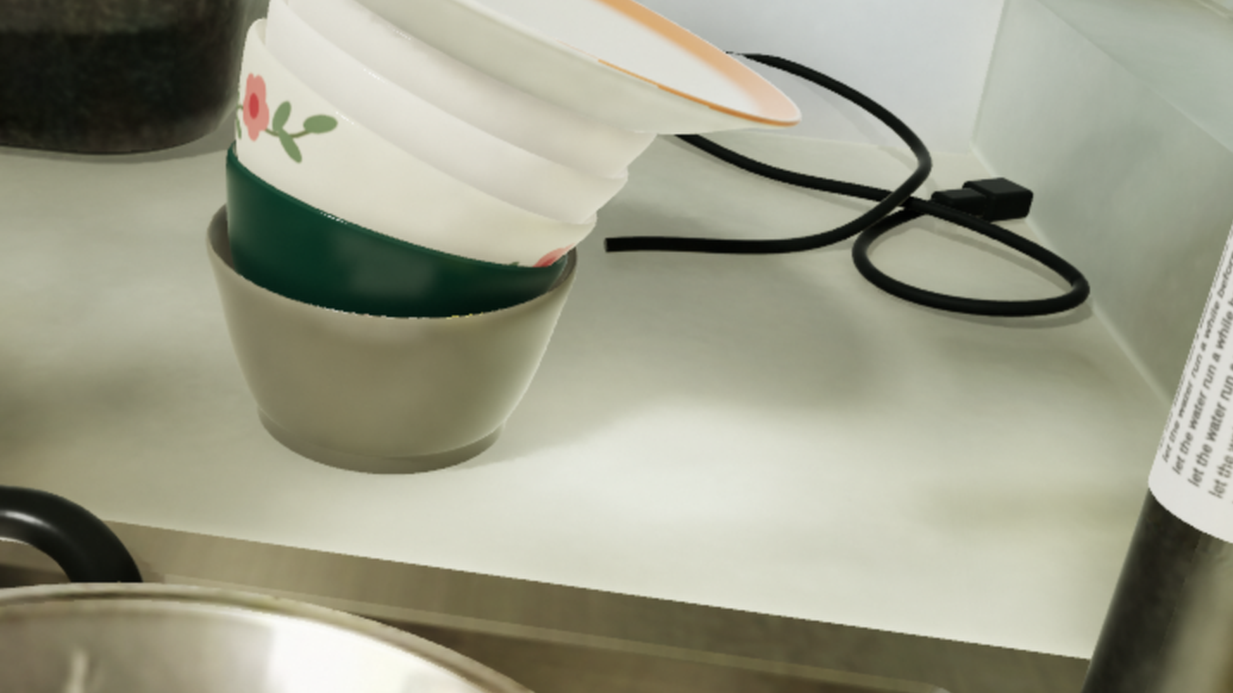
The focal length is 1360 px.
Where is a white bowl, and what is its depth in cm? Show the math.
Pixel: (475, 161)
Edge pixels: (267, 25), (601, 206)
Size in the image = sqrt((601 - 267)^2 + (206 - 25)^2) = 380 px
Physical size ≈ 11.7 cm
Depth = focal length * physical size / size in the image = 1360 * 11.7 / 380 = 41.9 cm
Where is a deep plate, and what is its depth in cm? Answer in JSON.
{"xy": [516, 9], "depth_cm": 50.8}
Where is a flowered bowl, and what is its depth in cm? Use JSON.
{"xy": [426, 199], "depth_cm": 39.6}
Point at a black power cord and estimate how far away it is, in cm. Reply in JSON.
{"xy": [1007, 309], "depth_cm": 58.9}
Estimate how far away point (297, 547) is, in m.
0.41
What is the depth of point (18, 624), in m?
0.34
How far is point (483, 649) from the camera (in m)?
0.39
